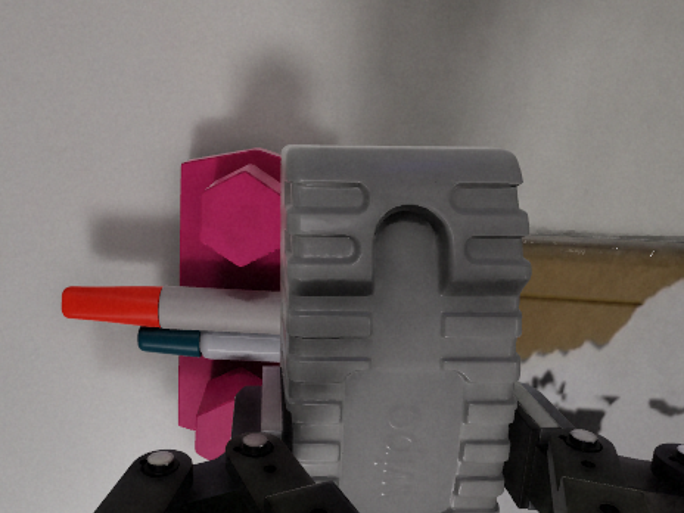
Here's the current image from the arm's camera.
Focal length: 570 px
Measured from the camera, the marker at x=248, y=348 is 9.8 in away.
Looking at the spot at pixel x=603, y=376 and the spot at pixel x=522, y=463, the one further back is the spot at pixel x=603, y=376.
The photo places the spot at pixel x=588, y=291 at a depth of 11.5 in.
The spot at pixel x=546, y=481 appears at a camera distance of 4.9 in.
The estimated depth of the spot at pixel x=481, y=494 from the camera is 5.5 in.
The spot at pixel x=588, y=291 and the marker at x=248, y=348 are 6.6 in apart.
